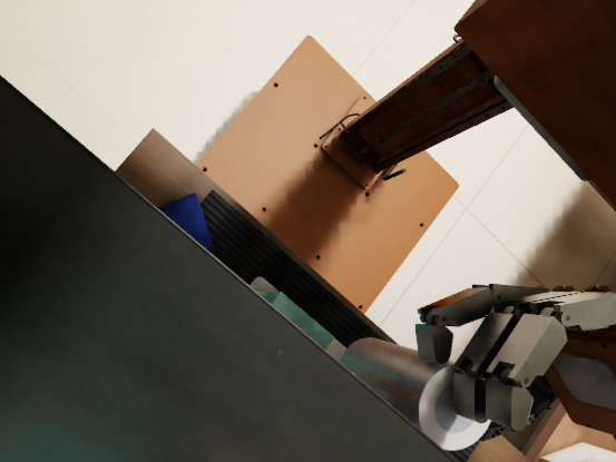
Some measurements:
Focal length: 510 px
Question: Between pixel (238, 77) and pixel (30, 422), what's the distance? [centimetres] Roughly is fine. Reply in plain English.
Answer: The distance separating pixel (238, 77) and pixel (30, 422) is roughly 160 cm.

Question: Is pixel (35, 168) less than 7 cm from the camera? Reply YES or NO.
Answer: NO

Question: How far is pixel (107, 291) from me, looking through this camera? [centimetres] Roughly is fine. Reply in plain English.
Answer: Pixel (107, 291) is at a depth of 15 cm.

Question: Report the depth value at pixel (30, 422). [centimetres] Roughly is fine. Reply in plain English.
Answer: From where the picture was taken, pixel (30, 422) is about 13 cm away.

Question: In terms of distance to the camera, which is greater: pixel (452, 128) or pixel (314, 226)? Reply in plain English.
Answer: Between pixel (452, 128) and pixel (314, 226), the more distant from the lens is pixel (314, 226).

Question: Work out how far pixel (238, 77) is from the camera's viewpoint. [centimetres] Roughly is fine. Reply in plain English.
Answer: Pixel (238, 77) is at a depth of 164 cm.

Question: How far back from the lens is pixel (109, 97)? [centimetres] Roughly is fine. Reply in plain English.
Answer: The picture puts pixel (109, 97) at a depth of 149 cm.

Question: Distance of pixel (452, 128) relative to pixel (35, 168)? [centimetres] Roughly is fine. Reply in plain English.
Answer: The vector from pixel (35, 168) to pixel (452, 128) has a length of 99 cm.

